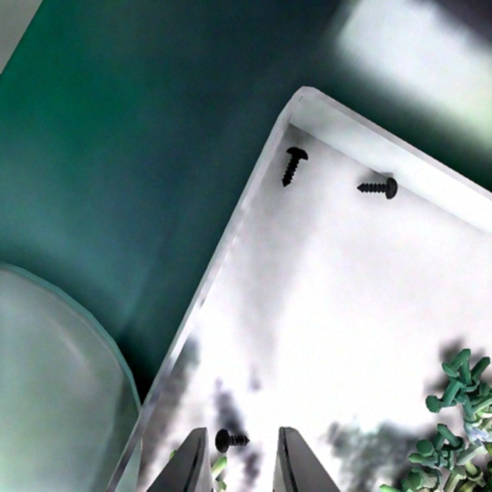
Which is closer to the gripper's jaws: the screws seen at (477,405), or the tiny screw seen at (221,445)?
the tiny screw
Between pixel (363,373) and the small dark screw seen at (382,188), which sits closer to the tool tip?
pixel (363,373)
I'm trying to aim at pixel (146,124) — tell me the sideways and up/down shift. (in inches) No need to be exact.
left: 1 inch, then up: 3 inches
Move the jaws to point at pixel (214,85): how far each way (inches)? No need to be exact.
left: 0 inches, then up: 3 inches
Would a 0.51 inches advance of the TCP along its approach vector fall short of pixel (214,85)?
yes
How far ahead along the tool axis is pixel (146,124) from the TCP (inches)? No need to be exact.
1 inch
